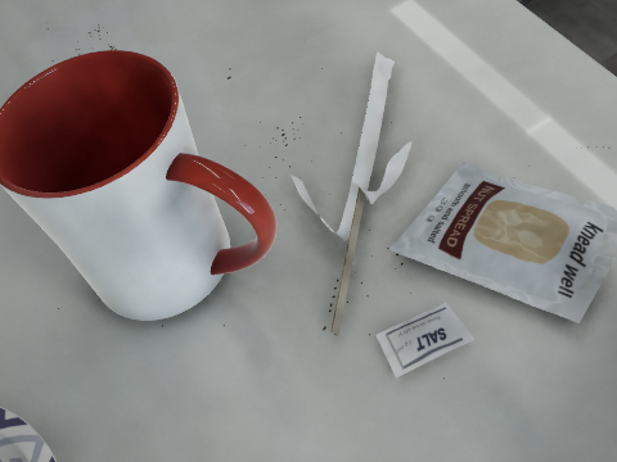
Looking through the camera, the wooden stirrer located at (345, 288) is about 0.464 m away.
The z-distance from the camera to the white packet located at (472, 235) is 0.460 m.
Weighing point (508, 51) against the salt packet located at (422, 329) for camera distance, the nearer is the salt packet located at (422, 329).
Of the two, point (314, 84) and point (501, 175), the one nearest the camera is point (501, 175).
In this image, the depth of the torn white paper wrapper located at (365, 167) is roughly 0.498 m.
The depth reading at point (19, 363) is 0.487 m.
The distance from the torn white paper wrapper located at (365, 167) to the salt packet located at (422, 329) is 0.099 m.
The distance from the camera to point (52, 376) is 0.478 m.
